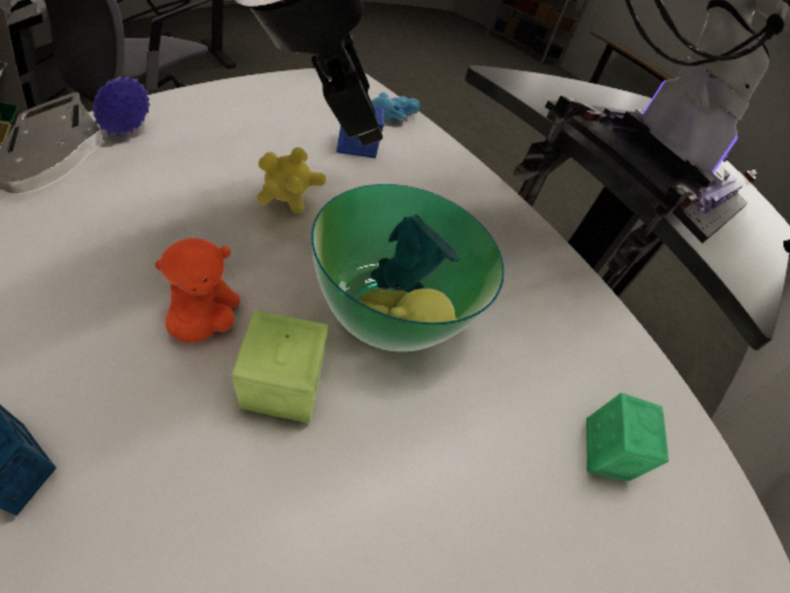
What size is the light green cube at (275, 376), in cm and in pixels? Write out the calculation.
Actual size ≈ 7.2 cm
Endpoints: (268, 414), (287, 316)
Size in pixels = √((287 − 268)² + (414 − 316)²) = 100 px
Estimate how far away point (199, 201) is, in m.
0.412
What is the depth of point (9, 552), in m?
0.188
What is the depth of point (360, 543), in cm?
25.5
